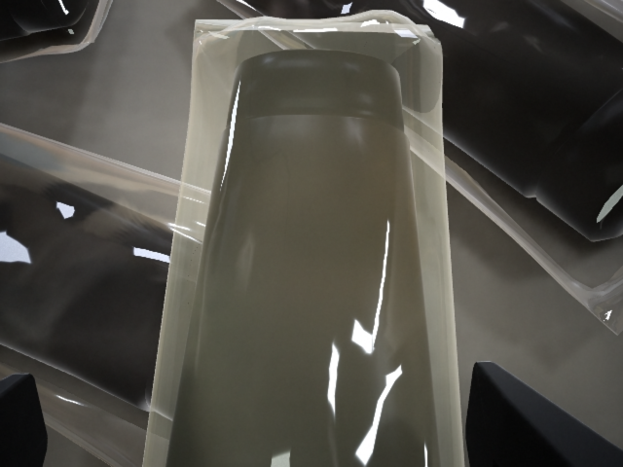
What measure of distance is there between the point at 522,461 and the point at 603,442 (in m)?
0.01

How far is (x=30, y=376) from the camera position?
0.10m

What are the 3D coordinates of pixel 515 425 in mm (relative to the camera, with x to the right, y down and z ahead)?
(24, 22, 82)

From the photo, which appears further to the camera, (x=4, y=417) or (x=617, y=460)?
(x=4, y=417)

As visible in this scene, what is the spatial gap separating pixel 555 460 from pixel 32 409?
0.07 metres

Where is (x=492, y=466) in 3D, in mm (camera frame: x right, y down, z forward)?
(24, 30, 93)

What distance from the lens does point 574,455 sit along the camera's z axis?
0.07 metres

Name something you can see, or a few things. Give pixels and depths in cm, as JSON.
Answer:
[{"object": "bagged tube", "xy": [269, 289], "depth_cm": 11.8}]

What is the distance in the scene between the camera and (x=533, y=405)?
0.08 m

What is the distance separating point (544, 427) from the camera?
77 millimetres

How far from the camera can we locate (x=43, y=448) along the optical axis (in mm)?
109

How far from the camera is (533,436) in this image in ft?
0.25

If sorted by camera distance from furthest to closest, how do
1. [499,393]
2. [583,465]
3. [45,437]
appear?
[45,437], [499,393], [583,465]

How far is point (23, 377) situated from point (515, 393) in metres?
0.07

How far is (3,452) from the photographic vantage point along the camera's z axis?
3.73 inches

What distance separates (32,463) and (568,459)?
0.08m

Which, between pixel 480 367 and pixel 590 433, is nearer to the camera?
pixel 590 433

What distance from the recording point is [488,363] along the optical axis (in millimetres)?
100
